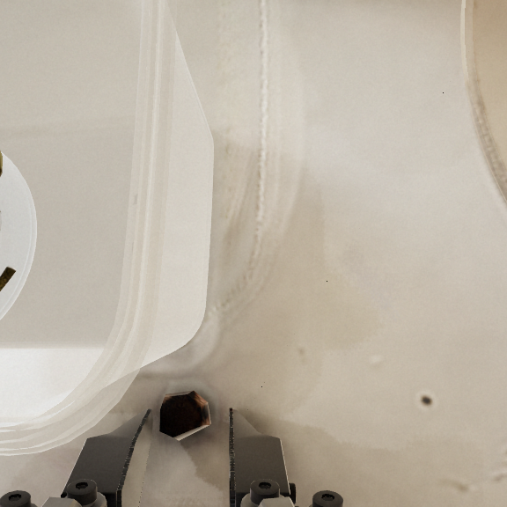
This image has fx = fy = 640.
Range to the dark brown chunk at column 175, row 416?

Close to 19.9 cm.

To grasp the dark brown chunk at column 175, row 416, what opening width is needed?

Approximately 1.5 cm.

